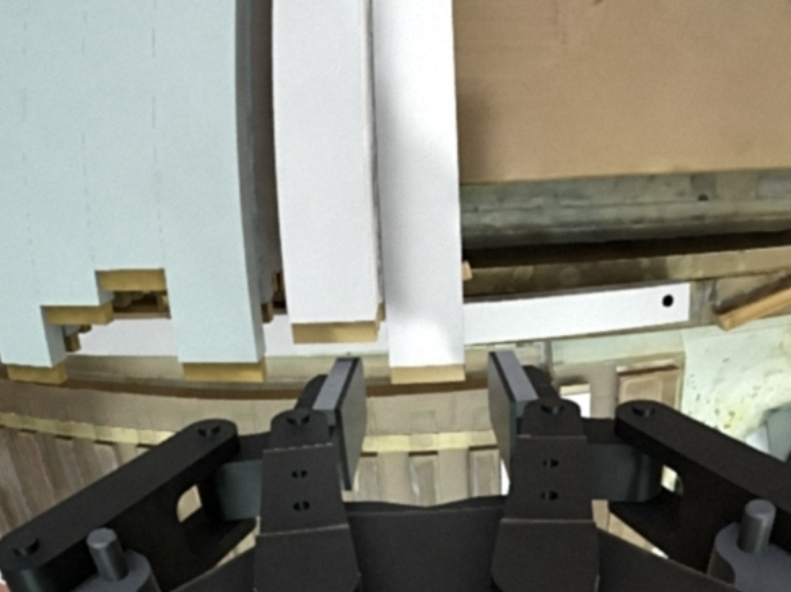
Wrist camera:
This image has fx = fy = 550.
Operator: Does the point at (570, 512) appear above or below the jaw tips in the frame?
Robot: In the frame, the point at (570, 512) is below the jaw tips.
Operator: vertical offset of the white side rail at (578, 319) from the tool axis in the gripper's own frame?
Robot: Shift 23mm down.
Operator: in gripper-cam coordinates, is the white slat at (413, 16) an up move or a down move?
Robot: Camera frame says up.
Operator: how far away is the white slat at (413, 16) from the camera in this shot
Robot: 147mm, roughly.
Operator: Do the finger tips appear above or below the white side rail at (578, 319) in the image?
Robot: The finger tips appear below the white side rail at (578, 319) in the image.
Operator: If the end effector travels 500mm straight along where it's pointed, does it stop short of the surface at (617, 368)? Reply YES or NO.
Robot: NO
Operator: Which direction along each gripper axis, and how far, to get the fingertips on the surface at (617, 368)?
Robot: You'd move 145mm right, 91mm down and 234mm forward.
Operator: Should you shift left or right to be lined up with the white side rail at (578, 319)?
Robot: Looks like right.
